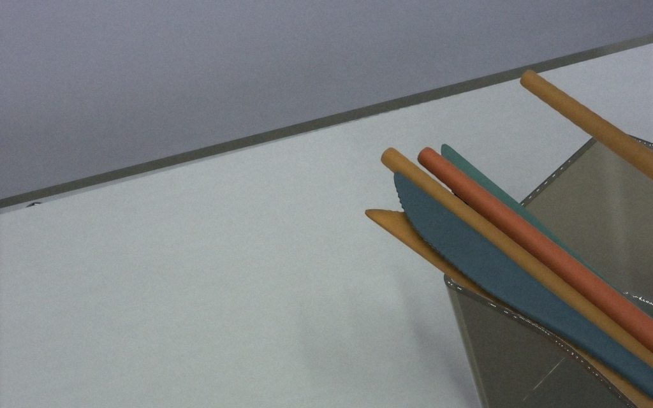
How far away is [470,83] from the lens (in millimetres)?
1900

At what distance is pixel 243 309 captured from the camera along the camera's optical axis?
17.15 inches

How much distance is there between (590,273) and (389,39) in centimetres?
28.7

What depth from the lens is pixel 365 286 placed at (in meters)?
0.433

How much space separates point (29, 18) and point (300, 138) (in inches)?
5.56

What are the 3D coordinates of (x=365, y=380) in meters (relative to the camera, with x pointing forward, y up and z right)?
(0.398, -0.057, 0.013)

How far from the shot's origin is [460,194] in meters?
0.339

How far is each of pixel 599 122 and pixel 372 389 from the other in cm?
11.0

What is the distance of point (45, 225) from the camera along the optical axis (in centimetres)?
49.8

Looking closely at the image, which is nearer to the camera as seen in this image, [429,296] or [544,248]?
[544,248]

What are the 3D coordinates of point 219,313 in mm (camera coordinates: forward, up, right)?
(437, -39, -38)

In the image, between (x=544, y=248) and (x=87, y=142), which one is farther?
(x=87, y=142)

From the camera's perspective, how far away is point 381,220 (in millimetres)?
335

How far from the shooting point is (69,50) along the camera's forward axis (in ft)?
1.863

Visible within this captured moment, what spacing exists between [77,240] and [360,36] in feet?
0.588

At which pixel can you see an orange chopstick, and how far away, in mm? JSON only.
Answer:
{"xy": [595, 295], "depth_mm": 321}

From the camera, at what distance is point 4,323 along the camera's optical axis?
455mm

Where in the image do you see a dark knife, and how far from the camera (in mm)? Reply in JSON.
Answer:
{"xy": [428, 214], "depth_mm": 334}

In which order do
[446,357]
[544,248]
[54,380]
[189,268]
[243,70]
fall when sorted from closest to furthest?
[544,248] → [446,357] → [54,380] → [189,268] → [243,70]
